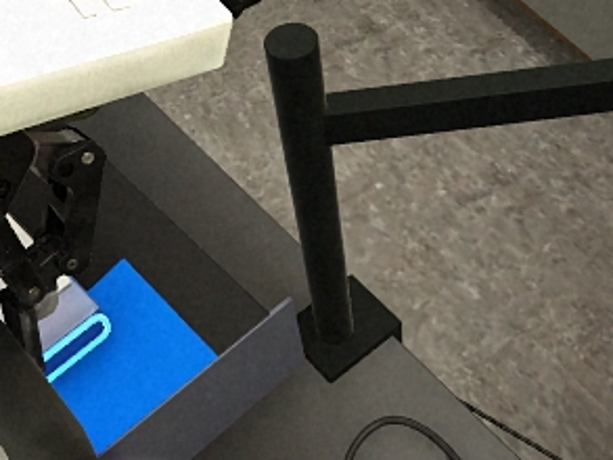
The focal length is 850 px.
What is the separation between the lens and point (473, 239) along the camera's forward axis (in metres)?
1.609

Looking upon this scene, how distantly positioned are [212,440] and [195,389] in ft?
0.241

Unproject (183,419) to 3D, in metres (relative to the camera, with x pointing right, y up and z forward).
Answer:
(-0.081, -0.123, 0.564)

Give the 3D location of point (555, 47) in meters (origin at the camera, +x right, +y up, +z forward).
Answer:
(0.555, 0.409, 1.889)

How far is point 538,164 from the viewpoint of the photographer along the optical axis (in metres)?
1.698

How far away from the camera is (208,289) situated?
0.583 m

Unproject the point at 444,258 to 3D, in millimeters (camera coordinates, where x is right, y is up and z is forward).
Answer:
(256, -51, 1591)

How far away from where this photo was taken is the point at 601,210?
1.617 metres

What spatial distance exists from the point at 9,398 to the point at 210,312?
9.54 inches

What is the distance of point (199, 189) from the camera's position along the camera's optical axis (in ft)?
2.479

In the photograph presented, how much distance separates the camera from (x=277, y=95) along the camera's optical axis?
1.441 feet

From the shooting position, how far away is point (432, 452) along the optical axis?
59.3 cm

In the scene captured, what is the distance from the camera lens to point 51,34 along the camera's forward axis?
0.736 ft

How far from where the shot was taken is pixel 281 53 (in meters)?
0.416

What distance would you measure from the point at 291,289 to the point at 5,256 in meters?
0.370
